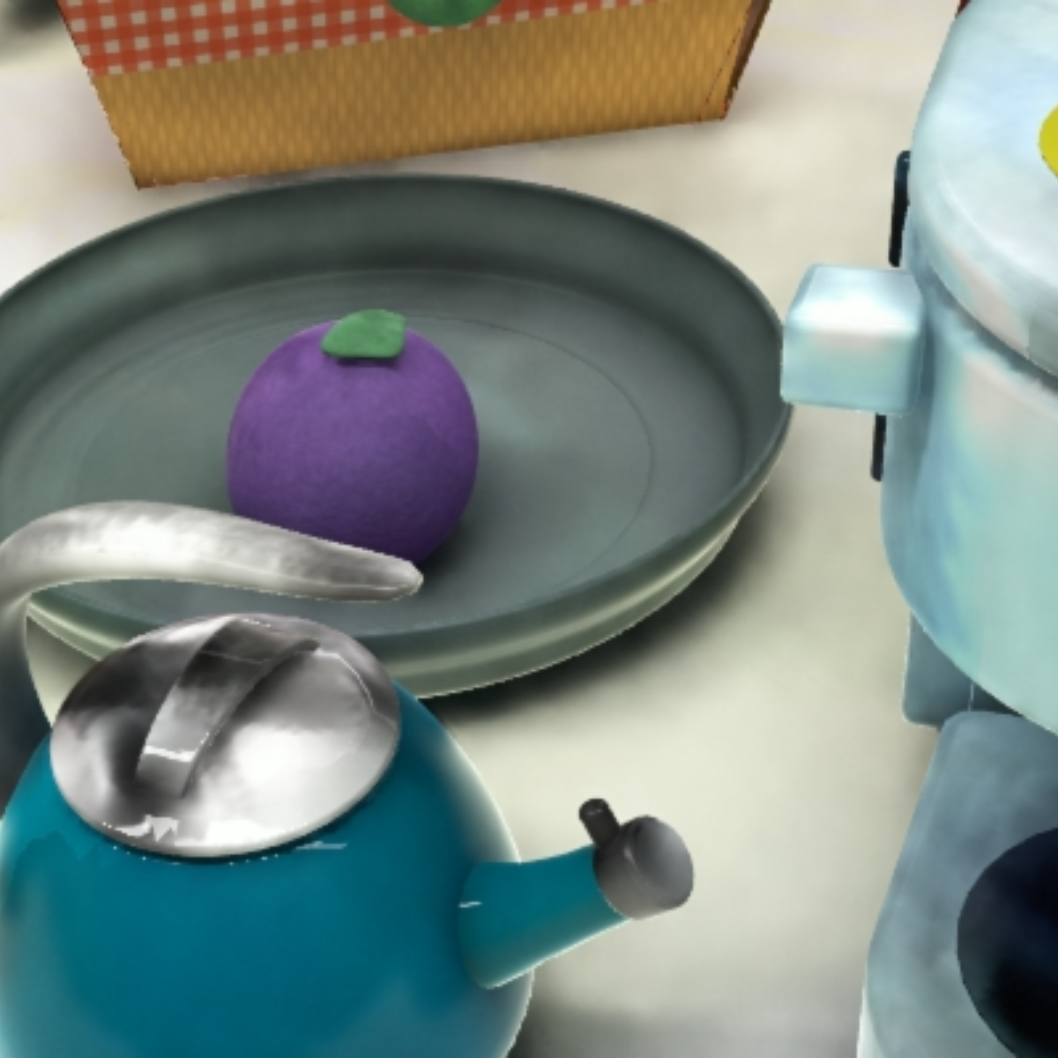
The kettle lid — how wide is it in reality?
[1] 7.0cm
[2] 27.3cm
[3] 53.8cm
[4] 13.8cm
[1] 7.0cm
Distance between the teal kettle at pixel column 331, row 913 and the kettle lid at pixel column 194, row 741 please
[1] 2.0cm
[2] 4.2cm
[2] 4.2cm
